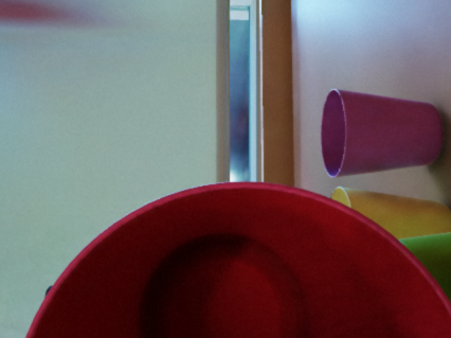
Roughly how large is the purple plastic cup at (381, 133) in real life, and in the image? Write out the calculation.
Physical size ≈ 10.7 cm
Opposite edges: (321, 133), (443, 133)
Size in the image = 443 − 321 = 122 px
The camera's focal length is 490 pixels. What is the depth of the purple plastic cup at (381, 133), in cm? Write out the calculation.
Distance = focal length × physical size / size in the image = 490 × 10.7 / 122 = 43.0 cm
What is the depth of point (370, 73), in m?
0.577
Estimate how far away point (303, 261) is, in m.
0.142
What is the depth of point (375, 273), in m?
0.102
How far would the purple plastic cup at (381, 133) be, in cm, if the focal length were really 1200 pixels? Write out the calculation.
Distance = focal length × physical size / size in the image = 1200 × 10.7 / 122 = 105.2 cm
